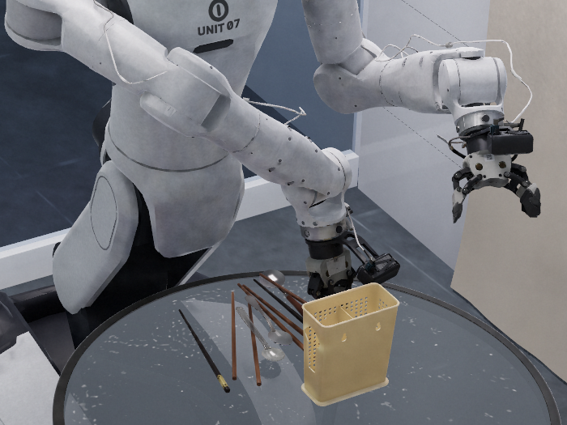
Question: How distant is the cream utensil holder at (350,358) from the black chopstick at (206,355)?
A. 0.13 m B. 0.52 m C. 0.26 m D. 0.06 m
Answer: C.

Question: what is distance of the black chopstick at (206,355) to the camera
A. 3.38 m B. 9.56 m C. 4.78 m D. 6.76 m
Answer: A.

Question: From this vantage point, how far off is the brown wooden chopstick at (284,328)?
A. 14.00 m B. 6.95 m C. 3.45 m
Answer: C.

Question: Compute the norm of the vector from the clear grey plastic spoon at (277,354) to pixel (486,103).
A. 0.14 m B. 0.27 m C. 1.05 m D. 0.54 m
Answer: D.

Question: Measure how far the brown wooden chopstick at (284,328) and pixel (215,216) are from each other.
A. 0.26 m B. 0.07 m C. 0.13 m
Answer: A.

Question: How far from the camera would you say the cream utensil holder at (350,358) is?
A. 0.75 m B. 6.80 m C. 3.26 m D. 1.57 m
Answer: C.

